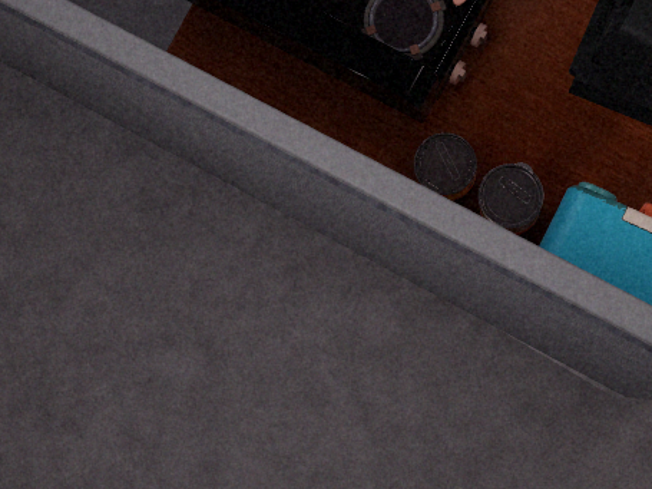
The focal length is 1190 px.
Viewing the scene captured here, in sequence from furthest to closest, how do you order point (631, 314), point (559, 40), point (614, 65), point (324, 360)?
point (324, 360), point (559, 40), point (614, 65), point (631, 314)

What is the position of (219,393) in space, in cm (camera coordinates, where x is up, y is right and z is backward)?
(-26.1, -18.6, -209.8)

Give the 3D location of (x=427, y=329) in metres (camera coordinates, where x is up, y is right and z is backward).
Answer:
(-0.147, 0.177, -2.061)

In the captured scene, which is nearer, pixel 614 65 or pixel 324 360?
pixel 614 65

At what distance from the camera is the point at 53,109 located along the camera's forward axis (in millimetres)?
2202

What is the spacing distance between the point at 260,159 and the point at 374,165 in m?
0.221

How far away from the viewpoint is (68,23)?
1.104 meters

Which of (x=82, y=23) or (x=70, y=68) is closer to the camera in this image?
(x=82, y=23)

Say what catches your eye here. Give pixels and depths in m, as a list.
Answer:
- tomato sauce can (506, 212): 1.240 m

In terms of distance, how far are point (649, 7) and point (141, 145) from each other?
4.227 ft

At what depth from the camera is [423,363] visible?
80.93 inches

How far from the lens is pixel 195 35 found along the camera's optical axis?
1390 millimetres

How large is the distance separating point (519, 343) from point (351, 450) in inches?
13.50

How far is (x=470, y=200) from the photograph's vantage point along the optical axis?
1.323 m

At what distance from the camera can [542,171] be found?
1.316 metres

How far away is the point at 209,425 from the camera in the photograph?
2094 mm

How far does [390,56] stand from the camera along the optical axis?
126.0cm

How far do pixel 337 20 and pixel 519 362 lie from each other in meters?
0.936
